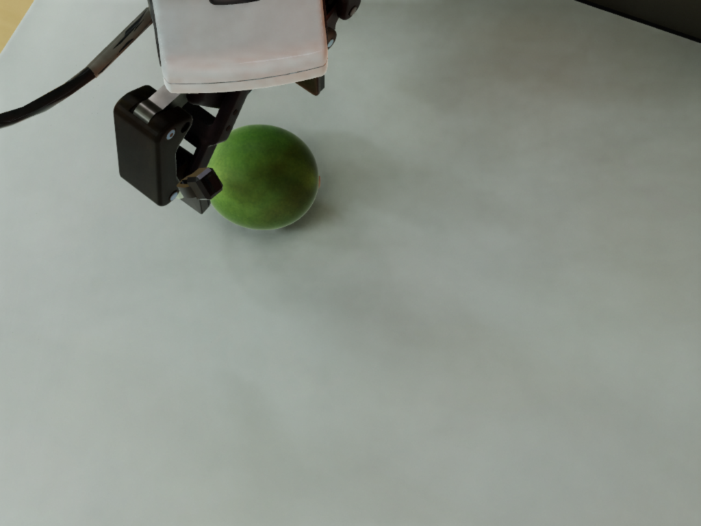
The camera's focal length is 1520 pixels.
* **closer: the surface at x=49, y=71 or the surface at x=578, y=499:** The surface at x=578, y=499.
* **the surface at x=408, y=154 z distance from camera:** 85 centimetres.
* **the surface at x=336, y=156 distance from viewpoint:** 85 centimetres.
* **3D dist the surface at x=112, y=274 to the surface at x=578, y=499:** 27 centimetres.
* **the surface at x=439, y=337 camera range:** 80 centimetres.
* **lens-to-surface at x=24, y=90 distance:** 88 centimetres.
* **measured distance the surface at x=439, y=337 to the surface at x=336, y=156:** 12 centimetres.
